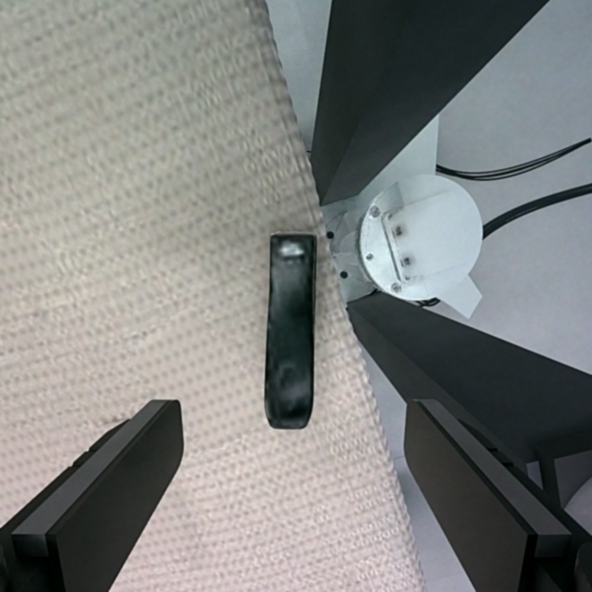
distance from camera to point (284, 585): 8 inches.
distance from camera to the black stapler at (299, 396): 5 inches.
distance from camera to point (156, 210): 6 inches.
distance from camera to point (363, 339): 31 inches.
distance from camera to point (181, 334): 7 inches.
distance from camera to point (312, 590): 8 inches.
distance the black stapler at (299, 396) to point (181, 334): 4 inches.
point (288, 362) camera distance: 5 inches.
